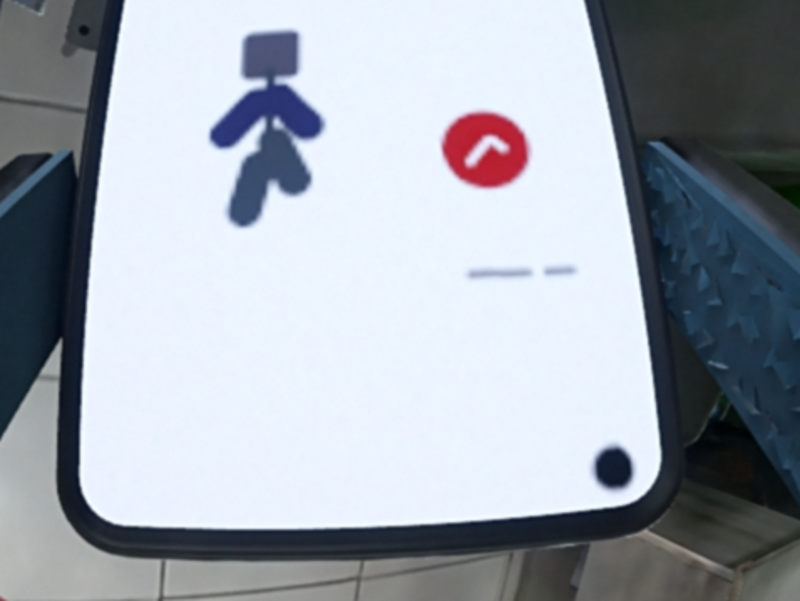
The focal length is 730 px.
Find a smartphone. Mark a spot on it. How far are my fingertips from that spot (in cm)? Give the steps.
Where the fingertips would meet: pixel (357, 209), depth ≈ 9.7 cm
Smartphone: pixel (355, 307), depth ≈ 8.4 cm
Ahead = object depth - fingertip depth = 8.4 - 9.7 = -1.3 cm
Right of the fingertips ≈ 0.0 cm
Down from the fingertips ≈ 1.1 cm
Total distance = √(ahead² + right² + down²) = √((-1.3)² + 0.0² + 1.1²) = 1.7 cm
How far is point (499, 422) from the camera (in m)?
0.079
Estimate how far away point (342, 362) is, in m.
0.082
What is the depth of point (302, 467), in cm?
7.8
